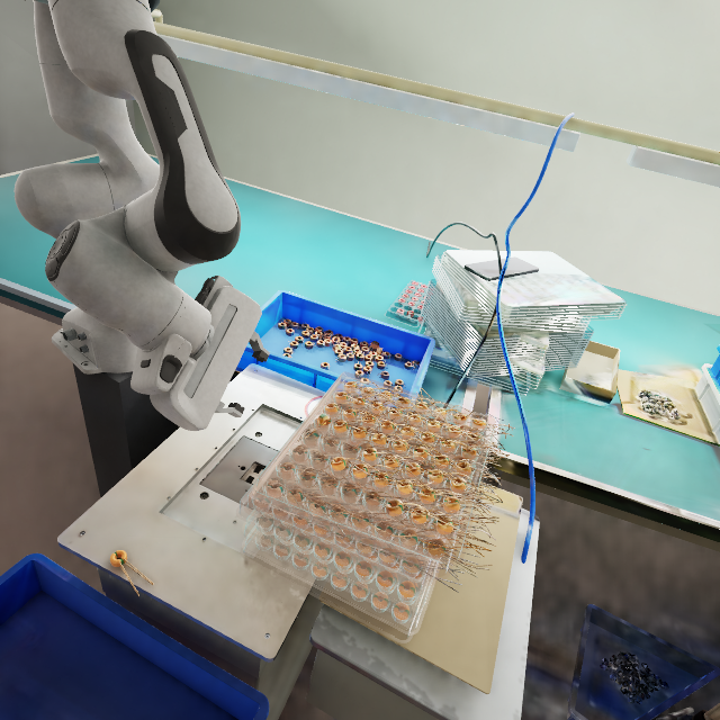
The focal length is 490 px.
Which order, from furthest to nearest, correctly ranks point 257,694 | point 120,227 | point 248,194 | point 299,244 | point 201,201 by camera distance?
point 248,194
point 299,244
point 257,694
point 120,227
point 201,201

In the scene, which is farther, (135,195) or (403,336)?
(403,336)

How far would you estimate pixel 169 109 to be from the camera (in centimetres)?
52.3

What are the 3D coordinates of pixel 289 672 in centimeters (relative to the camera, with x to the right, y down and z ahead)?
(-14.9, 66.1, 102.7)

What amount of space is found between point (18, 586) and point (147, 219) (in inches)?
23.77

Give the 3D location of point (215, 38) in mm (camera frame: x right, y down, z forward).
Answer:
(-398, -885, 1337)

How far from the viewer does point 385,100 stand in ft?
4.14

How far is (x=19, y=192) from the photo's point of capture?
752mm

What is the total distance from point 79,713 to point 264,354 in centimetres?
54.4

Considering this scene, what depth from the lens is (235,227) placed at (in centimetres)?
55.1

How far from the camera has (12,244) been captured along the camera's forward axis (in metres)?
1.38

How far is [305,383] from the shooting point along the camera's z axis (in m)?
1.08

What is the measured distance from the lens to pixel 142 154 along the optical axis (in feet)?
2.71

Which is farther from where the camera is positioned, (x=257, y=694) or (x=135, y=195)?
(x=135, y=195)

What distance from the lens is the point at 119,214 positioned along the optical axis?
1.845ft

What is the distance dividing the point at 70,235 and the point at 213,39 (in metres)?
1.13

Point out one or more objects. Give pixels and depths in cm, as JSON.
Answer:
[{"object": "clear tray", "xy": [362, 505], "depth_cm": 59.1}, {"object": "blue air hose", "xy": [500, 288], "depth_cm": 103.2}]

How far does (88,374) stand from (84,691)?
542mm
